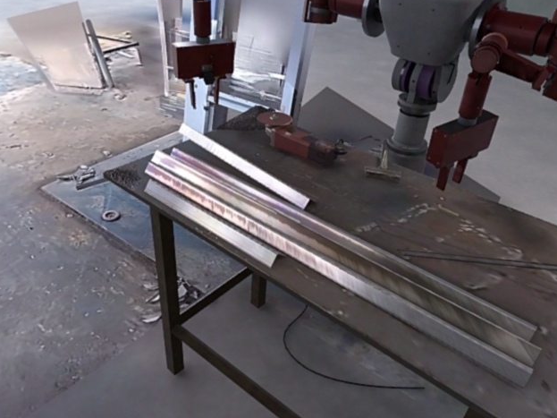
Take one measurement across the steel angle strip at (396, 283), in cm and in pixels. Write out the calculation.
Physical size ≈ 100.7 cm
Endpoints: (154, 154), (536, 358)
Size in the image = √((536 − 154)² + (358 − 154)²) = 433 px
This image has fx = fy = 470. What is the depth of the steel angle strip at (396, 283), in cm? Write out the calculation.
Depth = focal length × physical size ÷ size in the image = 470 × 100.7 ÷ 433 = 109.3 cm
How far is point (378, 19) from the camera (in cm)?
143.0
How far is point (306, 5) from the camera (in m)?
1.553
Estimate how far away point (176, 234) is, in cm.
237.1
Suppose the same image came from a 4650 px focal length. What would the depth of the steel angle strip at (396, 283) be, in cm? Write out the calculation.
Depth = focal length × physical size ÷ size in the image = 4650 × 100.7 ÷ 433 = 1081.4 cm
